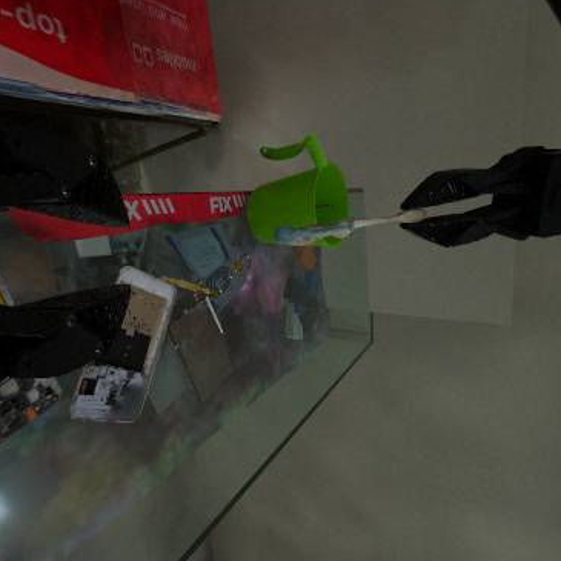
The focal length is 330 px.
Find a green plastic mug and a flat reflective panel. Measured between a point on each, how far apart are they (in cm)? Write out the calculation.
Green plastic mug: at (275, 195), depth ~ 45.9 cm
Flat reflective panel: at (199, 328), depth ~ 43.1 cm
Offset in the image plane ~ 20.9 cm
Depth offset = 45.9 - 43.1 = 2.8 cm
Straight-line distance = sqrt(offset in the image plane**2 + depth offset**2) = sqrt(20.9**2 + 2.8**2) = 21.1 cm
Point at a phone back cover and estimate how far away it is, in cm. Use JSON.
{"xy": [154, 309], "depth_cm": 37.4}
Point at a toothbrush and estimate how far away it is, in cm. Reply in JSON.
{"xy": [309, 237], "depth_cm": 31.0}
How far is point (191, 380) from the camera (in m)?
0.423
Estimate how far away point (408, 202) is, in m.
0.312
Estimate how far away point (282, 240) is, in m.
0.309
